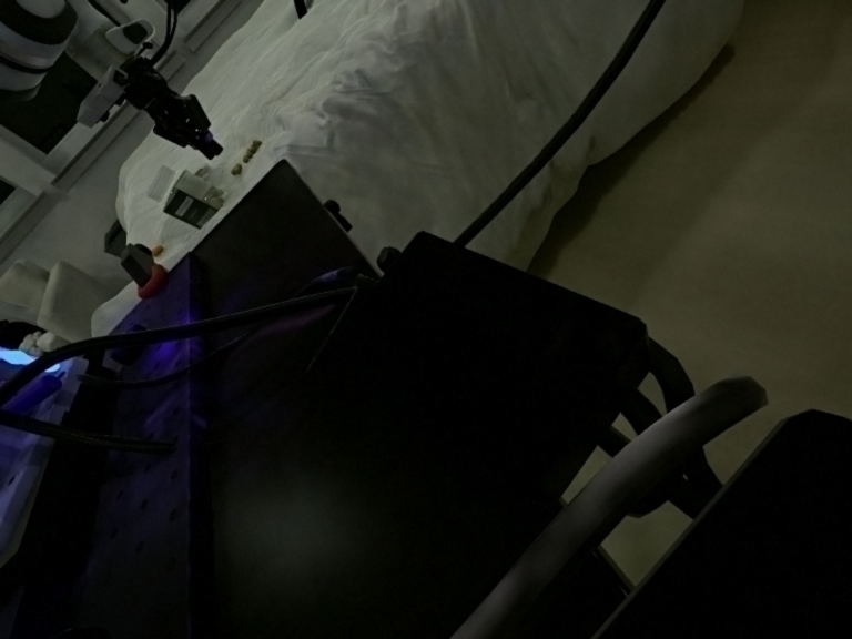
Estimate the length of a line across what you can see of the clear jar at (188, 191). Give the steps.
Physical size ≈ 8.7 cm
Edge pixels: (174, 217), (197, 176)
Size in pixels = √((197 − 174)² + (217 − 176)²) = 47 px
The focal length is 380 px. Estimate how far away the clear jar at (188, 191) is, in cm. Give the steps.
Depth = focal length × physical size / size in pixels = 380 × 8.7 / 47 = 70.3 cm
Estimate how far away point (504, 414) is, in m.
0.10
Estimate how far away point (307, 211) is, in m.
0.33
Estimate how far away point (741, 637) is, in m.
0.07
